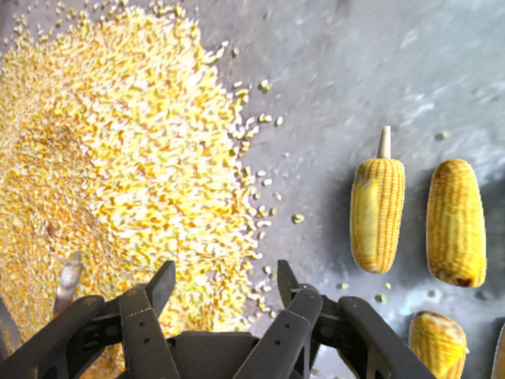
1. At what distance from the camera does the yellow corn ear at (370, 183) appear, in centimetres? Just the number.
25.9
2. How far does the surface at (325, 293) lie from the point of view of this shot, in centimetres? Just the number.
34.0
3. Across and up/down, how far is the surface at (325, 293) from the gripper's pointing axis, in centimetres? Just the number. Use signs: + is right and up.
[15.9, -14.0]
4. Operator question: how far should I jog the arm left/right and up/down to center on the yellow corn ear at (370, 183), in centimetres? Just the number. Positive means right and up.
[18.3, 5.6]
